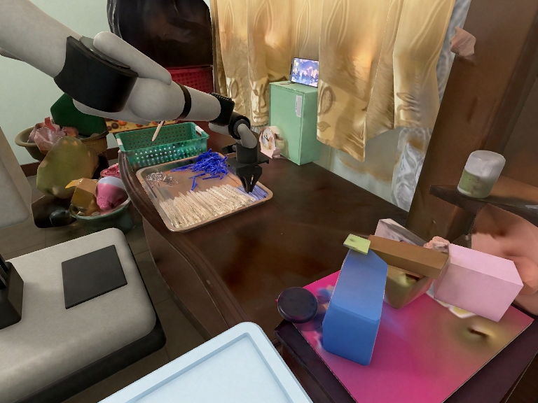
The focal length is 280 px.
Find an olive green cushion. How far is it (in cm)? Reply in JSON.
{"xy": [54, 182], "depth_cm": 125.6}
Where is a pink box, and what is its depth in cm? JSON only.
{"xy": [475, 285], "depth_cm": 37.7}
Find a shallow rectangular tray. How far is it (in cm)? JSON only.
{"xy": [183, 184], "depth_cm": 88.0}
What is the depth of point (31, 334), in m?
0.671
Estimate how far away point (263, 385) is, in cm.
27.3
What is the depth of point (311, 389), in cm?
36.6
